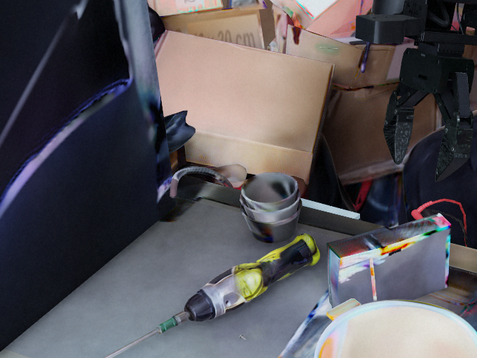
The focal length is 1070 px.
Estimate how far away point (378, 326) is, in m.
1.279
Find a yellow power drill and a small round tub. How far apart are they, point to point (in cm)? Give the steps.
Yellow power drill: pixel (276, 262), depth ~ 146.4 cm
Small round tub: pixel (270, 184), depth ~ 160.3 cm
Offset in the image plane ~ 10.6 cm
Depth offset = 160.3 - 146.4 = 13.9 cm
Distance = sqrt(offset in the image plane**2 + depth offset**2) = sqrt(10.6**2 + 13.9**2) = 17.5 cm
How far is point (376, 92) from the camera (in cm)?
214.4
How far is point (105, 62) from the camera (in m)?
1.441
